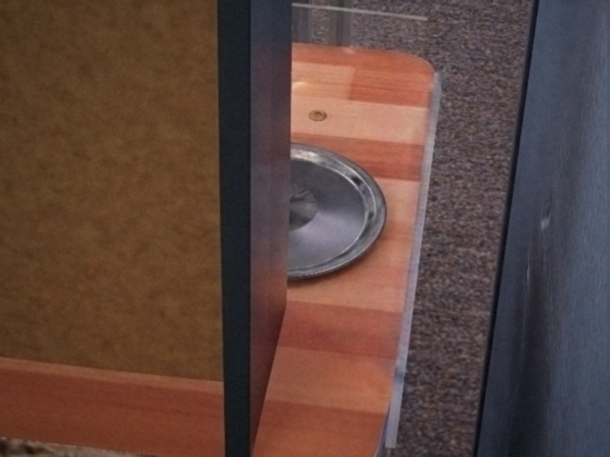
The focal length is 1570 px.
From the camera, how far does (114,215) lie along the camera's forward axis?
56.8 cm

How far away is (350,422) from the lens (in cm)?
60.0

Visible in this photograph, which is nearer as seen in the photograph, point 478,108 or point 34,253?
point 34,253

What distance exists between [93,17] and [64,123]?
0.05 m

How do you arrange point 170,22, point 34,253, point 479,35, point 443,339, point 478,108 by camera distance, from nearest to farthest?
point 170,22
point 34,253
point 443,339
point 478,108
point 479,35

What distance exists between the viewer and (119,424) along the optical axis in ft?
1.96

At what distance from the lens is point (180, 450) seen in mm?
587

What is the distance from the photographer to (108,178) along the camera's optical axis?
1.827 ft

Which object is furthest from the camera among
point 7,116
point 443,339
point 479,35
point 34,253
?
point 479,35

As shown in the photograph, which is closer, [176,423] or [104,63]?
[104,63]

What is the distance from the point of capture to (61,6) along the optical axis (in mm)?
514

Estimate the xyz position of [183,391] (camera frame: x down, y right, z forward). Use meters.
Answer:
(0.064, -0.047, 0.610)

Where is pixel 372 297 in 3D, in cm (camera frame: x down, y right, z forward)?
(2.9, 2.8, 65.5)

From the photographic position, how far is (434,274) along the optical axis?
1.47 meters

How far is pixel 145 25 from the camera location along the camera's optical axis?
514 millimetres

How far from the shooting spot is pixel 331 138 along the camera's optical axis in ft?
2.43

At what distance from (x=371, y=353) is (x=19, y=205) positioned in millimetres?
154

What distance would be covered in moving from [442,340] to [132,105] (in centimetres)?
89.3

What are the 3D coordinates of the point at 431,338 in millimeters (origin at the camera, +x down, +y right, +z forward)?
(98, 113, 1399)

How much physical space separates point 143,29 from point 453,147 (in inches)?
44.34

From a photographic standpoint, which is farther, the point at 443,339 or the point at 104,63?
the point at 443,339

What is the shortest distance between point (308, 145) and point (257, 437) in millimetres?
181

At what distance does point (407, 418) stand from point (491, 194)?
323 mm
